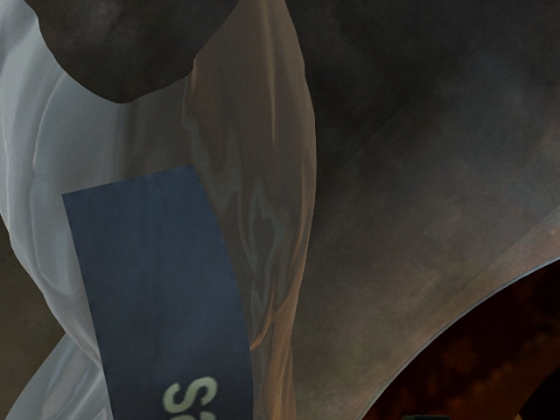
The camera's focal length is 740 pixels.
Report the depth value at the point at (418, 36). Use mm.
Approx. 140 mm.
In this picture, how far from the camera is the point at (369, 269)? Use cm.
Approx. 16.1 cm.
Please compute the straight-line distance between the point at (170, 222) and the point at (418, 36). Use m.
Approx. 0.076 m.
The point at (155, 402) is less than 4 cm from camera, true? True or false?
False.
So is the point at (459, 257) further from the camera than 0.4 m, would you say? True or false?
False.
